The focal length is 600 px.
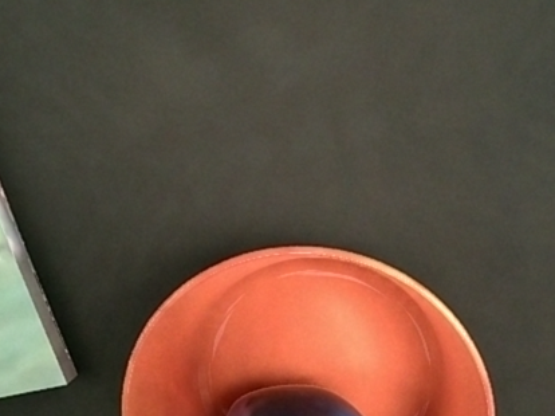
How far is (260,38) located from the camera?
21.3 cm

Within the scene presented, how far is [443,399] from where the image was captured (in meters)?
0.210

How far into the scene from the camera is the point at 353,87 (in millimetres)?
211

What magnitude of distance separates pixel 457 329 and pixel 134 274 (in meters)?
0.126

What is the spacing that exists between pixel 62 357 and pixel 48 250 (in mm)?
42

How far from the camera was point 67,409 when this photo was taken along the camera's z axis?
9.84 inches

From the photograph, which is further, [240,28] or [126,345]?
[126,345]

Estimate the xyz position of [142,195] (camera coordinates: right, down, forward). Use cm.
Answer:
(-4.8, -0.4, 22.9)

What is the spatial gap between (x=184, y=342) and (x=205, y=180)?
0.192 ft

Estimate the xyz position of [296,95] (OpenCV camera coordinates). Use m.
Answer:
(0.007, -0.038, 0.214)

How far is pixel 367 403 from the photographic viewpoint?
0.224m

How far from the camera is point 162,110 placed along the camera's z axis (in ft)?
0.732

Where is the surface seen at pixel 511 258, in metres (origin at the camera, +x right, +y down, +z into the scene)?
(0.085, 0.018, 0.210)

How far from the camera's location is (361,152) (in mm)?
213

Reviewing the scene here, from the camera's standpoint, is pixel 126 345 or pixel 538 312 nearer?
pixel 538 312

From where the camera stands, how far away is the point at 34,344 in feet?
0.777

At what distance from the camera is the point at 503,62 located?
0.659ft

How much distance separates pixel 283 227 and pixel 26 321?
0.104 m

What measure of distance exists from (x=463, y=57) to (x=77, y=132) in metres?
0.138

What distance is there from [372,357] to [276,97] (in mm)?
101
